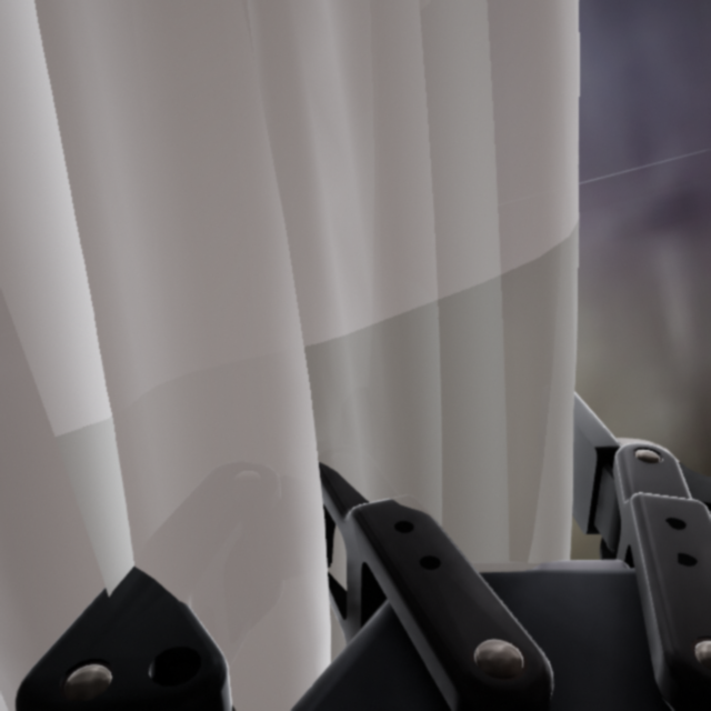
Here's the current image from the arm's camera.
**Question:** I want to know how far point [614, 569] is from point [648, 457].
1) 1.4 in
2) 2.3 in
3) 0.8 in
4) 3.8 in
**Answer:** 1

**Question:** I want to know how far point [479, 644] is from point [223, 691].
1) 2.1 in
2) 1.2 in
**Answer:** 2

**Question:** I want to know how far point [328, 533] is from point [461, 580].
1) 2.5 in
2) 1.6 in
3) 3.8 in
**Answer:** 2

